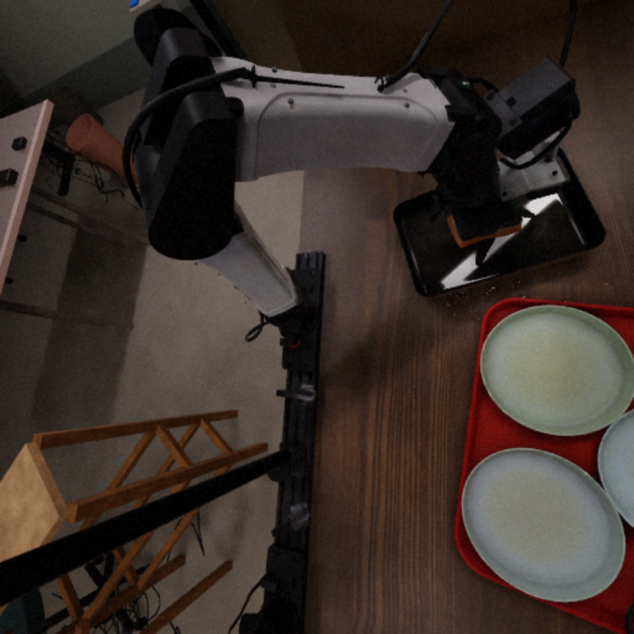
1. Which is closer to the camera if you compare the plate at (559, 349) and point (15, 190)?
the plate at (559, 349)
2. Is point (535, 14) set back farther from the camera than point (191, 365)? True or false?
false
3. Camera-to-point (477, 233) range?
41.5 centimetres
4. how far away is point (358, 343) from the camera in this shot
59.1 centimetres
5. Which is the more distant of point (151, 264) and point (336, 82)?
point (151, 264)
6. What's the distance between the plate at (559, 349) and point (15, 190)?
188.1 centimetres
